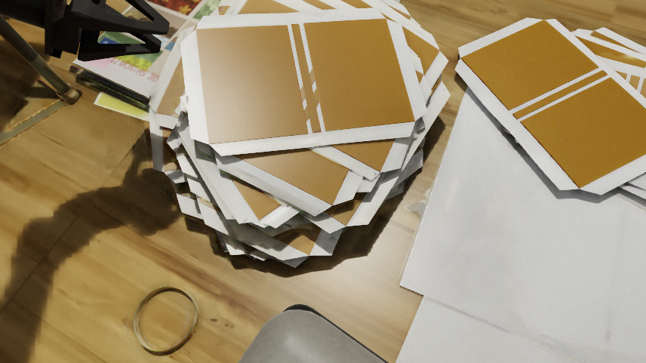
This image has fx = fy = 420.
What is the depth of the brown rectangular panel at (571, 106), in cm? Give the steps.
True size: about 29.0 cm
Opposite edges: (501, 29), (635, 177)
Size in pixels = sqrt((635 - 501)^2 + (177 - 29)^2) = 200 px
Distance = focal length * true size / size in pixels = 420 * 29.0 / 200 = 60.9 cm
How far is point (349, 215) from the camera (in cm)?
50.2
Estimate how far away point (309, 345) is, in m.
0.33
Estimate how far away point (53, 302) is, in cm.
56.3
